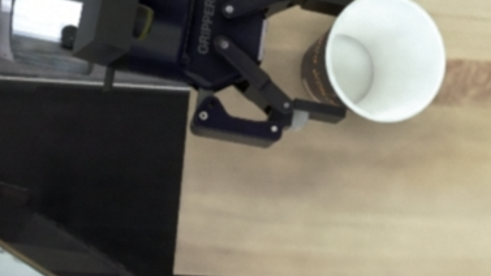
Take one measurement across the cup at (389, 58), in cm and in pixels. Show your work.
True size ≈ 9.2 cm
Edges: (321, 36), (444, 76)
Size in the image = √((444 − 321)² + (76 − 36)²) = 129 px
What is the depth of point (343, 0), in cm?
49.5
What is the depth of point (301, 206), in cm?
55.9
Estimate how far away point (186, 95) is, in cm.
147.9
